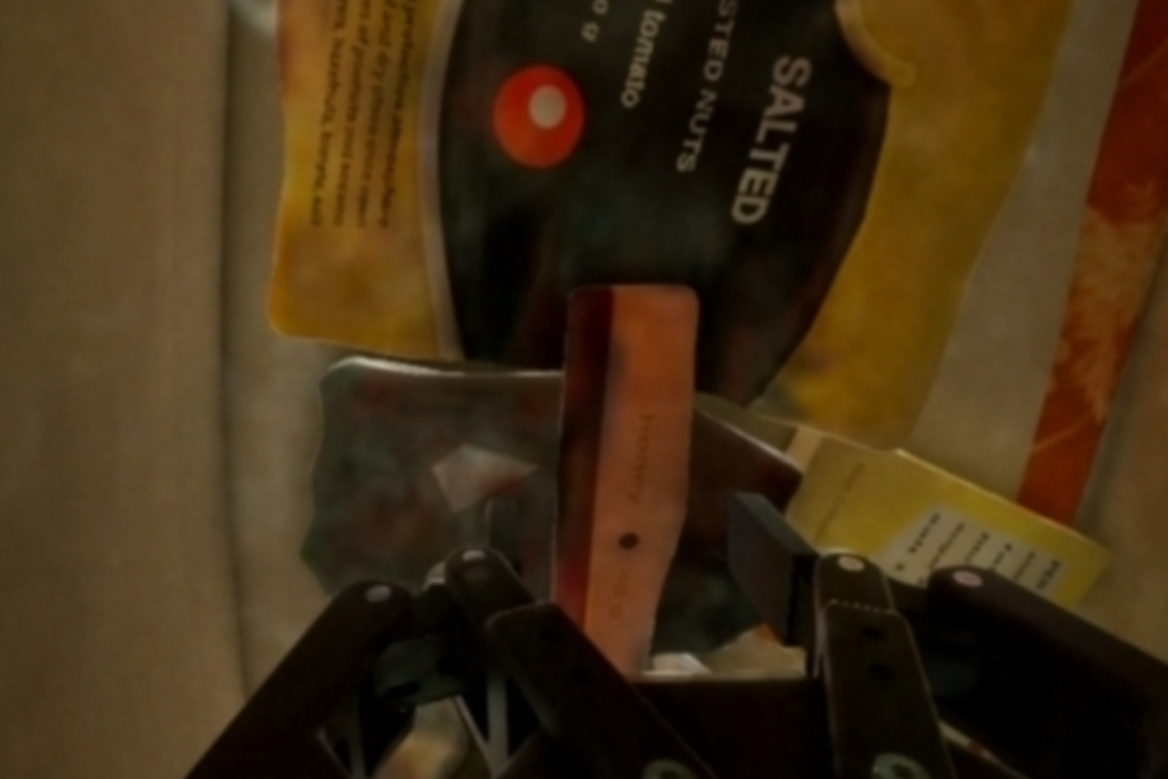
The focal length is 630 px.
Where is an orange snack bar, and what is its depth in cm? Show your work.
Pixel: (631, 429)
Opposite edges: (557, 473), (687, 481)
Size in the image = √((687 - 557)² + (481 - 473)²) = 130 px
True size ≈ 3.2 cm
Distance from the camera = focal length · true size / size in the image = 630 · 3.2 / 130 = 15.5 cm
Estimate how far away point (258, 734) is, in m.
0.080
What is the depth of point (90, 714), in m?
0.177
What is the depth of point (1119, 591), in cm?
24.1
